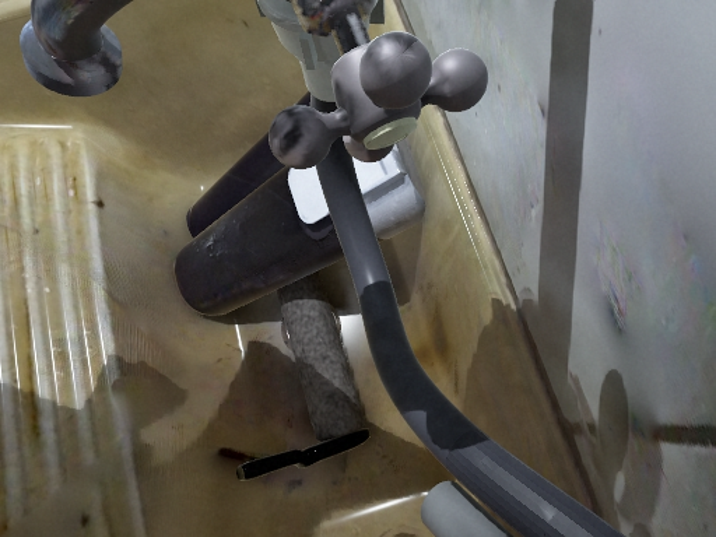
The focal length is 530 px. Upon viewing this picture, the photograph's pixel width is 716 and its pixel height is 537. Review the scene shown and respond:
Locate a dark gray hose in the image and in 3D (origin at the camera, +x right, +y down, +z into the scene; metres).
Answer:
(532,516), at (0.050, 0.071, 0.152)

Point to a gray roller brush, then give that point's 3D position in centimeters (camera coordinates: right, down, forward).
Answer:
(311, 308), at (-5.1, 4.3, 57.5)

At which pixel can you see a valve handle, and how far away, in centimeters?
(395, 101), 11.1 centimeters

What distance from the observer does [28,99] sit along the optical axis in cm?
51.5

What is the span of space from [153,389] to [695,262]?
1.545 ft

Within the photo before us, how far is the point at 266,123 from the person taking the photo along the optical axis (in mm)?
644

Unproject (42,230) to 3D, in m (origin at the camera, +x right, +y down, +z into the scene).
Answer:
(-0.295, -0.036, 0.495)

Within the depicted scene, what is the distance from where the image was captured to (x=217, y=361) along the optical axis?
0.60 metres

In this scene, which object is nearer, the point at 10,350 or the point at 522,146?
the point at 522,146

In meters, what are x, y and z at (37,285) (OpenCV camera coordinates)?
(-0.288, 0.016, 0.475)

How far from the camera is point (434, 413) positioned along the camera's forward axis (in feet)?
0.62

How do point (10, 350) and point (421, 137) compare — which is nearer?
point (421, 137)

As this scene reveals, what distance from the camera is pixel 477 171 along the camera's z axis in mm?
333

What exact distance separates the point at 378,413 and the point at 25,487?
1.098ft

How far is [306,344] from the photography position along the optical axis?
56.4cm

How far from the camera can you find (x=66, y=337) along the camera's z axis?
465 millimetres

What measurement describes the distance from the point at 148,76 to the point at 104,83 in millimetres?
418

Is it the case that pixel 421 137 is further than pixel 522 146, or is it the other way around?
pixel 421 137

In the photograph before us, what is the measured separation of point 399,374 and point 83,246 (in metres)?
0.41

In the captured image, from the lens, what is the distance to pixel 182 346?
57.0 cm
